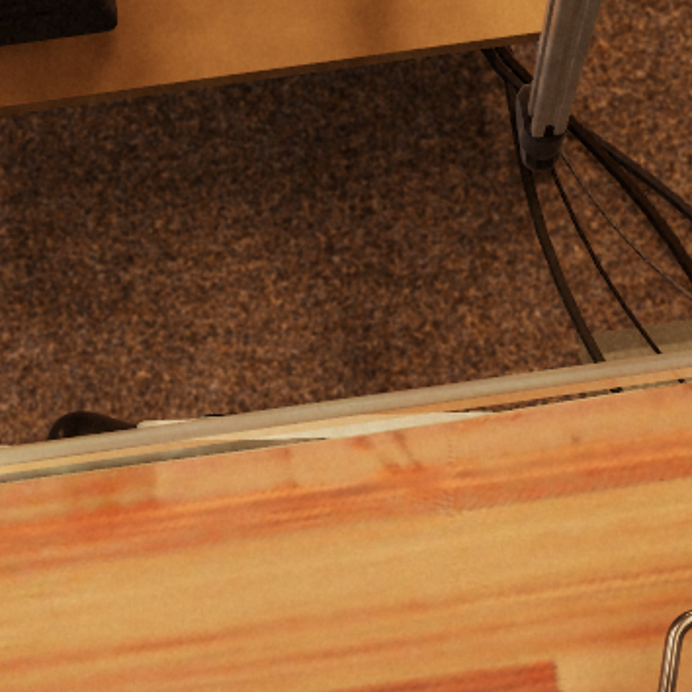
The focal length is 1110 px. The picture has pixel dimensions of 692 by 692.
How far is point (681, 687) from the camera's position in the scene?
19.2 centimetres

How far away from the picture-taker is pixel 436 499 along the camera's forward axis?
202mm

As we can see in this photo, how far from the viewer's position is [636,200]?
2.388 feet

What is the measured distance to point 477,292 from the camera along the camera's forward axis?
2.418ft

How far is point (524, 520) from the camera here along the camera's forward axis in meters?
0.200

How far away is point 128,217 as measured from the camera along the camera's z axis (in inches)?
30.19

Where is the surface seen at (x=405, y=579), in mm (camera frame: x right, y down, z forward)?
(11, 43, 200)

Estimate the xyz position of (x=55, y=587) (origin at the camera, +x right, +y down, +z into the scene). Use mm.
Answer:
(-53, 44, 206)

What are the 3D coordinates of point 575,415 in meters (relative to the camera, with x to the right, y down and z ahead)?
(0.042, 0.013, 0.202)

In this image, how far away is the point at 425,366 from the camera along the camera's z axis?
0.733 m

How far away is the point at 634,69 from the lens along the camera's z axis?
2.457ft

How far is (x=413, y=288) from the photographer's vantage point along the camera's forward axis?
2.433 ft
